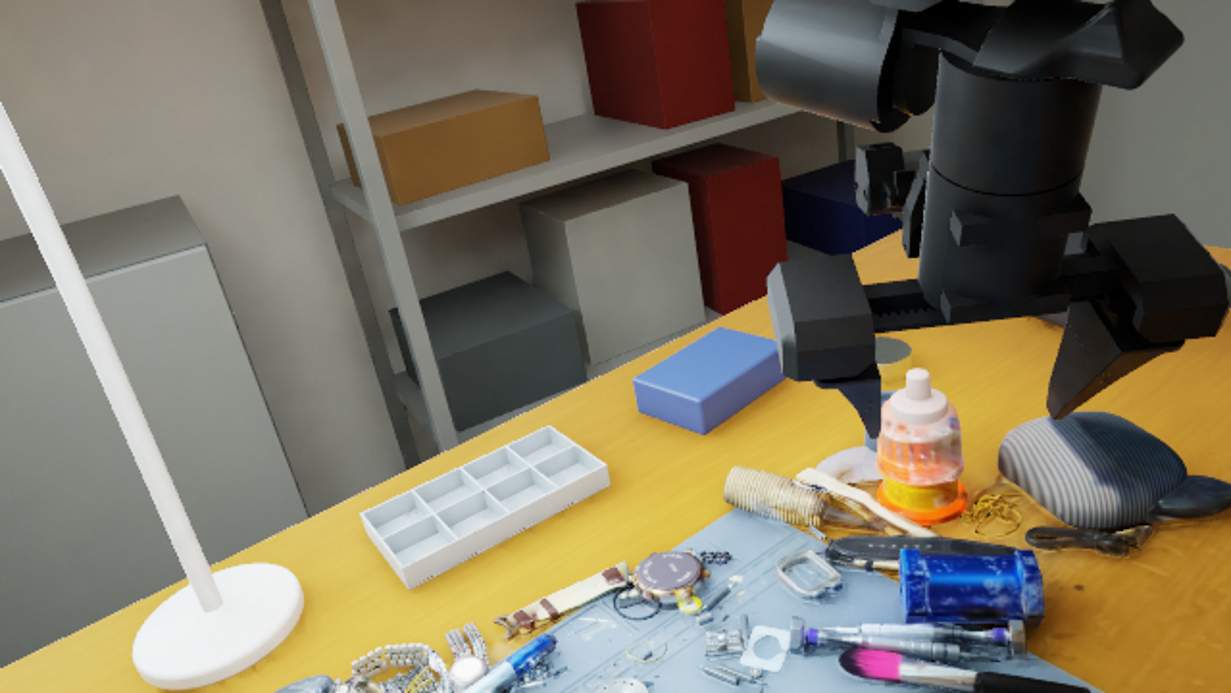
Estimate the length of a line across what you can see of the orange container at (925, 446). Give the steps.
Physical size: about 5.2 cm
Opposite edges: (877, 449), (961, 444)
Size in the image = sqrt((961 - 877)^2 + (449 - 444)^2) = 84 px
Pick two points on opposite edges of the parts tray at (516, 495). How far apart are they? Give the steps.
Physical size: about 17.7 cm
Opposite edges: (381, 554), (583, 448)
Size in the image = sqrt((583 - 381)^2 + (554 - 448)^2) = 228 px
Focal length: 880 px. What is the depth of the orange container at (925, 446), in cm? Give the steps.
Depth = focal length * physical size / size in the image = 880 * 5.2 / 84 = 54.5 cm
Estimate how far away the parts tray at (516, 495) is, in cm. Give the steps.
Depth = focal length * physical size / size in the image = 880 * 17.7 / 228 = 68.3 cm
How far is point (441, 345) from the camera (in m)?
1.57
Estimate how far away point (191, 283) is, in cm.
119.3
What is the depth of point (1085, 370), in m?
0.41
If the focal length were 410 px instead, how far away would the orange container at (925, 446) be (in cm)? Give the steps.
Depth = focal length * physical size / size in the image = 410 * 5.2 / 84 = 25.4 cm
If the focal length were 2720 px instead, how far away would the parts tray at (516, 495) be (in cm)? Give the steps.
Depth = focal length * physical size / size in the image = 2720 * 17.7 / 228 = 211.2 cm
